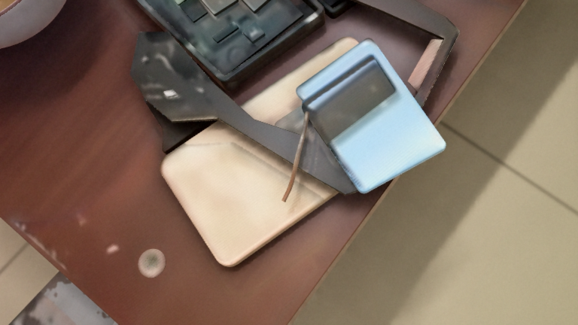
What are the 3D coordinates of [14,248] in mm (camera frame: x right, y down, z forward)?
(-217, 68, 433)

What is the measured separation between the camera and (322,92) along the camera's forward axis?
278 millimetres

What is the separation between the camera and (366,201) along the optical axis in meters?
0.277

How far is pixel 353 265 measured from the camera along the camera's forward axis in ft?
1.327

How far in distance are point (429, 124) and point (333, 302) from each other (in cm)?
18.2

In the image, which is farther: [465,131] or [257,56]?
[465,131]

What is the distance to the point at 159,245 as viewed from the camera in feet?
0.931

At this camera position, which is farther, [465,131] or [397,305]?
[465,131]

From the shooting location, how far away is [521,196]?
410 mm

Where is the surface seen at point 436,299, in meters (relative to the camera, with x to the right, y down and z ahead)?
(0.105, 0.097, 0.391)

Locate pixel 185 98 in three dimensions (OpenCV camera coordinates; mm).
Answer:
(-54, -34, 289)

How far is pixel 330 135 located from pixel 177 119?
0.080 metres

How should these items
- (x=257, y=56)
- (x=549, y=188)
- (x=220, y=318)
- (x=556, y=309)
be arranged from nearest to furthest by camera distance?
1. (x=220, y=318)
2. (x=257, y=56)
3. (x=556, y=309)
4. (x=549, y=188)

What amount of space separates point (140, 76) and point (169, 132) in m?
0.034

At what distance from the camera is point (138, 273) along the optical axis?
281 millimetres

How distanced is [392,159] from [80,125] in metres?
0.175

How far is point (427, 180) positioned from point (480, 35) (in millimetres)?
149

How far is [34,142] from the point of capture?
1.019ft

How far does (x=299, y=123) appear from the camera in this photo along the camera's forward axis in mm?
280

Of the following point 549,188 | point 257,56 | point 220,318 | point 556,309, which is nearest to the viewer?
point 220,318

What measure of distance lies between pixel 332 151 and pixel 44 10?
6.67 inches

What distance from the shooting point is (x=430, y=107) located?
0.944 feet
